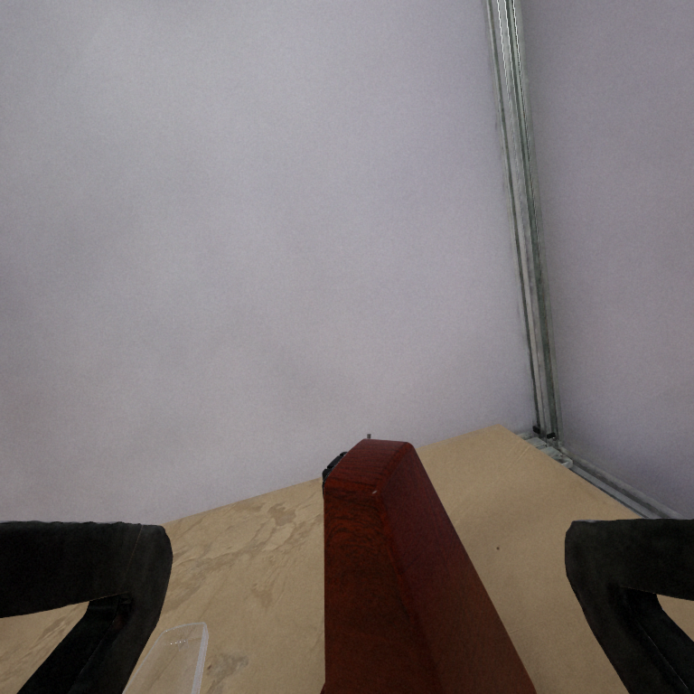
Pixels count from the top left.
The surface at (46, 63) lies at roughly 0.392 meters from the camera.
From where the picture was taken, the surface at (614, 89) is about 0.357 meters away.
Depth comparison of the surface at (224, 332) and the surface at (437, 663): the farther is the surface at (224, 332).
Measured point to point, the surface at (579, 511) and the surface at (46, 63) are 0.694 meters apart.
